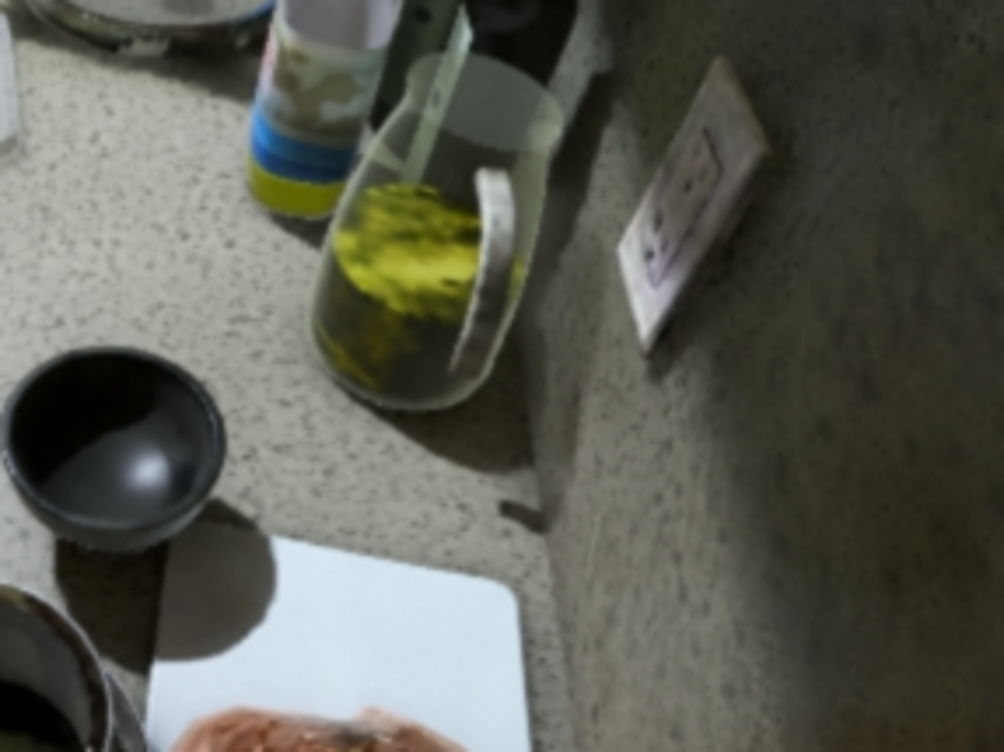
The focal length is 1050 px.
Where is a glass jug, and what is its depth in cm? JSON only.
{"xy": [453, 285], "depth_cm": 51.2}
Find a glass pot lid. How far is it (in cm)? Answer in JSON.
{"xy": [180, 1], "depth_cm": 73.1}
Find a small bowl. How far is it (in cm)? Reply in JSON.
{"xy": [117, 438], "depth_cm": 45.6}
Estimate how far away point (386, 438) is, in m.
0.554
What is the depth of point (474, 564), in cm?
51.5
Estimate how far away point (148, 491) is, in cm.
44.4
